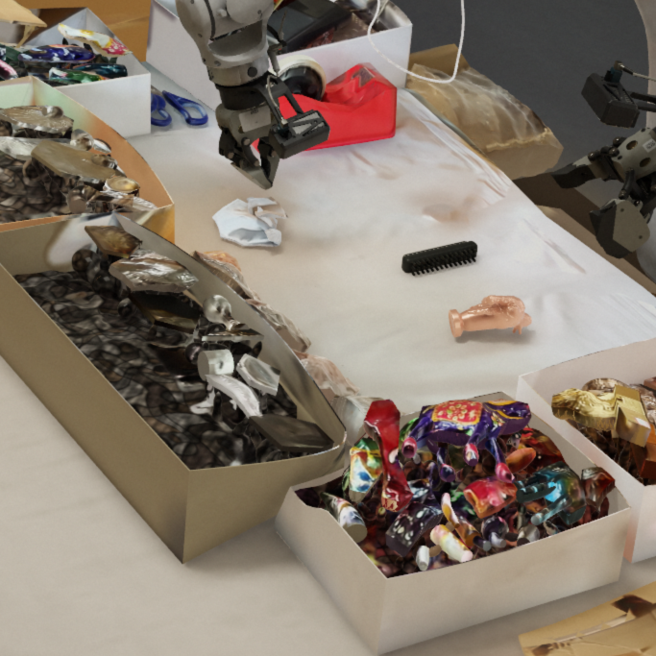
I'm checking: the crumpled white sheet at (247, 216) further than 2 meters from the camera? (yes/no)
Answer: Yes
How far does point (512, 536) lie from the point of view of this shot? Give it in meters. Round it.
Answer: Around 2.6 meters
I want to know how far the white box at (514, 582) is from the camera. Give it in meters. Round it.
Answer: Around 2.6 meters
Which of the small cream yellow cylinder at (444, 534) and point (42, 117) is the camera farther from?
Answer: Point (42, 117)
